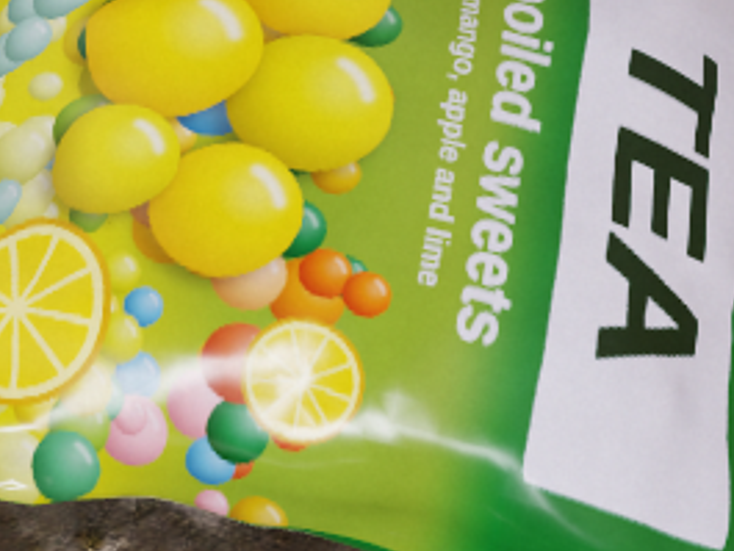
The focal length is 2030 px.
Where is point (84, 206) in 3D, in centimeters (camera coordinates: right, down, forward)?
(-4.2, -1.0, 29.9)

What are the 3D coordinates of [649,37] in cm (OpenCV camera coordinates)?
(4.4, -3.7, 31.7)

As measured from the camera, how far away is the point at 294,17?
310 mm

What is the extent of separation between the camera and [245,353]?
28.8cm

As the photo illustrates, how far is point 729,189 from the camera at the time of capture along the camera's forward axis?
0.32 m

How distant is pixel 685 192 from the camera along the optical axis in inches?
12.19

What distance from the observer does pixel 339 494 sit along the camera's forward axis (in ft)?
0.94

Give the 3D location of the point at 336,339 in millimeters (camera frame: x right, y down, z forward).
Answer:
(-4, 9, 288)

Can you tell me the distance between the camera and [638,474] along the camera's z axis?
0.945 ft

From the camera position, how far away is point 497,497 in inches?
11.24

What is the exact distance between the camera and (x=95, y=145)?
304mm

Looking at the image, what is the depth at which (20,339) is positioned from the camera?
29.6cm
